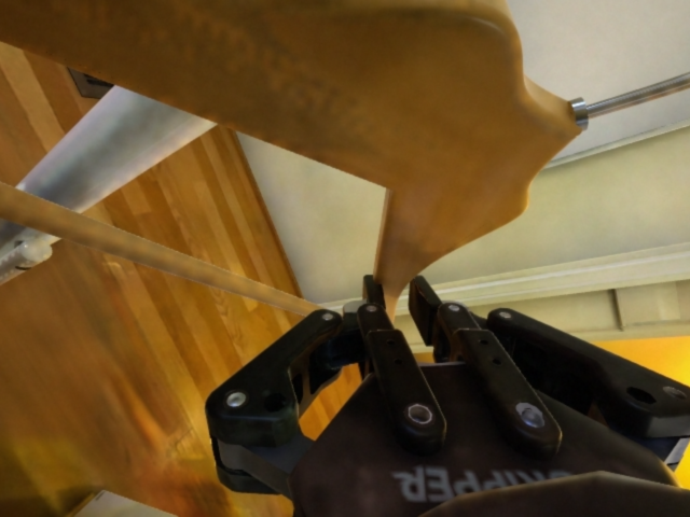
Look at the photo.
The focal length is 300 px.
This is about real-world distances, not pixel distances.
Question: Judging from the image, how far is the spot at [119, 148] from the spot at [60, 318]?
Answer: 73 cm.

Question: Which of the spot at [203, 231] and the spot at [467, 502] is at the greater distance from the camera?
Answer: The spot at [203, 231].

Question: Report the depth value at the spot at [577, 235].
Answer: 90 cm.

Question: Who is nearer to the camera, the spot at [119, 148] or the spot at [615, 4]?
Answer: The spot at [119, 148].

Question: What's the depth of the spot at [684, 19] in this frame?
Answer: 68 cm.

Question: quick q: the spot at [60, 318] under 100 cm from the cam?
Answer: Yes.

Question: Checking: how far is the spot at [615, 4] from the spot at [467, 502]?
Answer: 111 cm.

